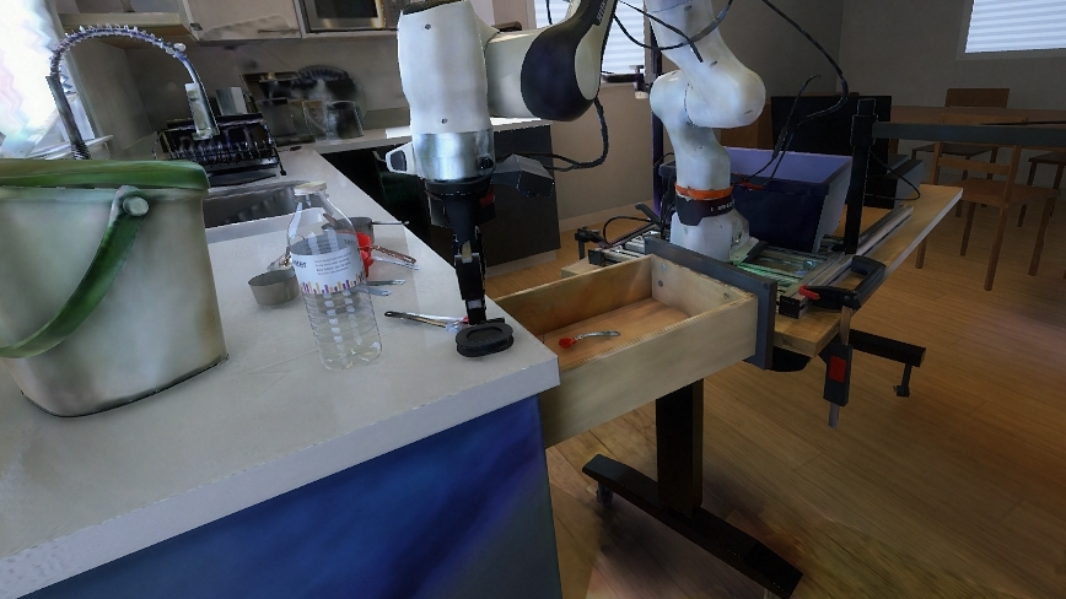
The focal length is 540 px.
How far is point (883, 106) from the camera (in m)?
1.461
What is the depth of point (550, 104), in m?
0.568
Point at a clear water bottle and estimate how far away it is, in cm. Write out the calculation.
Position in the image: (318, 254)
Edges: (310, 194), (354, 370)
Size in the image = √((354 - 310)² + (370 - 194)²) = 181 px
Actual size ≈ 18.7 cm
Depth = focal length · actual size / size in the image = 540 · 18.7 / 181 = 55.8 cm
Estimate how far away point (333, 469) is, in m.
0.474
